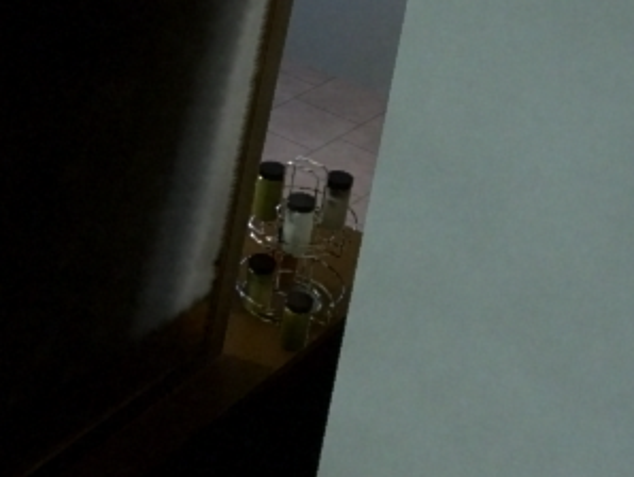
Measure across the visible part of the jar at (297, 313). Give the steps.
Real size ~ 9.4 cm
Endpoints: (291, 351), (301, 291)
Size in pixels = sqrt((301 - 291)**2 + (351 - 291)**2) = 61 px
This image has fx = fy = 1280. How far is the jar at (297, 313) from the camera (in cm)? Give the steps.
Distance = focal length * real size / size in pixels = 1280 * 9.4 / 61 = 197.2 cm
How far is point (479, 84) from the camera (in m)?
1.500
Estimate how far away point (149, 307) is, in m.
1.714
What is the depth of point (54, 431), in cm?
166.2
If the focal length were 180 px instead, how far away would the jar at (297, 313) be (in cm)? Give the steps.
Distance = focal length * real size / size in pixels = 180 * 9.4 / 61 = 27.7 cm
